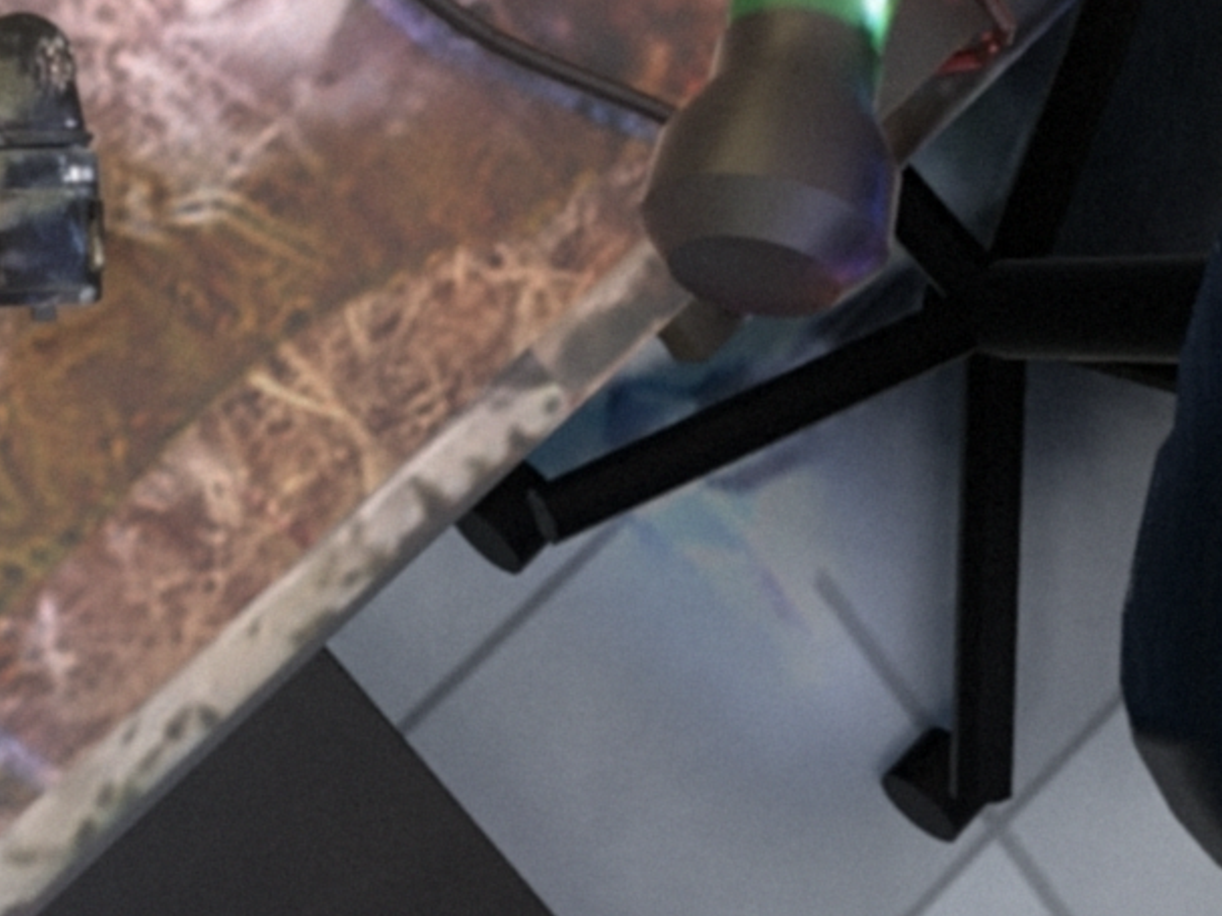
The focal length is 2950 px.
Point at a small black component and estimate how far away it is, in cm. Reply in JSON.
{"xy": [17, 244], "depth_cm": 40.6}
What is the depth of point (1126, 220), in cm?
173.8
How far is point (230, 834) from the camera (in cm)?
126.9
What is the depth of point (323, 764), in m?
1.283
